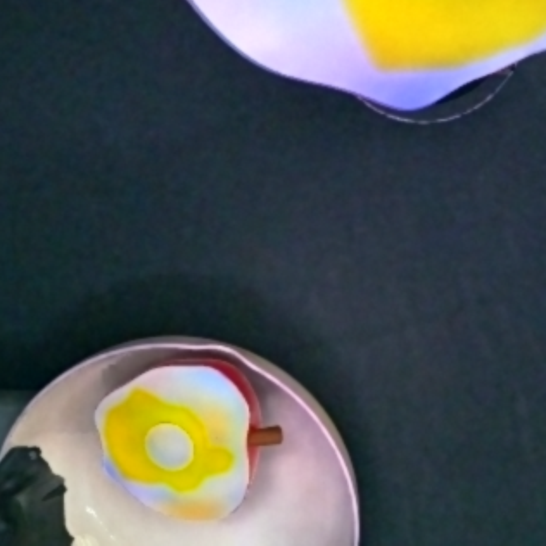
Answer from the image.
Query: Let's figure out how wide the toy food located at (203, 406) is. In centimeters, please. Digits only.
Result: 5.1
Query: How far off is the toy food located at (203, 406) from whoever took this picture (centimeters)? Digits only.
Result: 31.9
